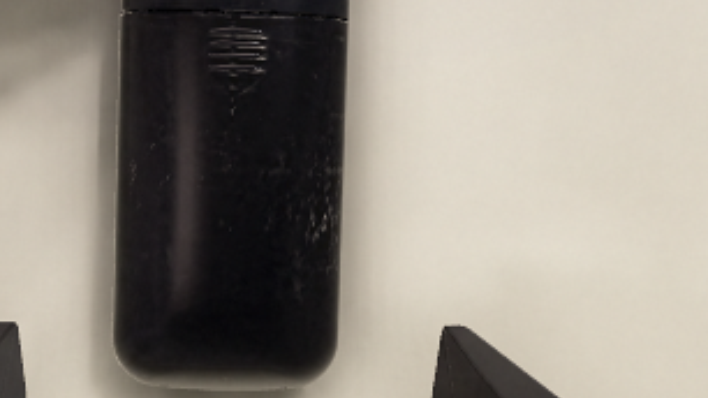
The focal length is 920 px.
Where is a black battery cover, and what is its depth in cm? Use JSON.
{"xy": [188, 278], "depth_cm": 14.2}
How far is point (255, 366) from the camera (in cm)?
14.4
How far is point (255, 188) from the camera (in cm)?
14.2
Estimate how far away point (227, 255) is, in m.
0.142
